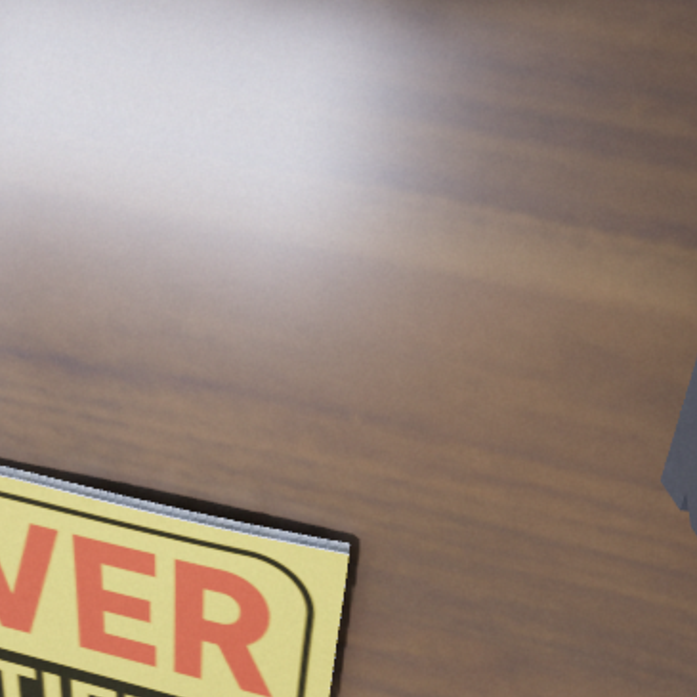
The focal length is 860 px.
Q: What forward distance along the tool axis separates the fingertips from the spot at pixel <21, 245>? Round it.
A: approx. 9 cm
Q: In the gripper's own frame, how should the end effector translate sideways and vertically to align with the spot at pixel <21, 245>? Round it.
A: left by 4 cm / down by 3 cm
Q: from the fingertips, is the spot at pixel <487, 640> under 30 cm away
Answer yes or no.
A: yes
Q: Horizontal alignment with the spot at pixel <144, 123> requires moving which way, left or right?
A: left
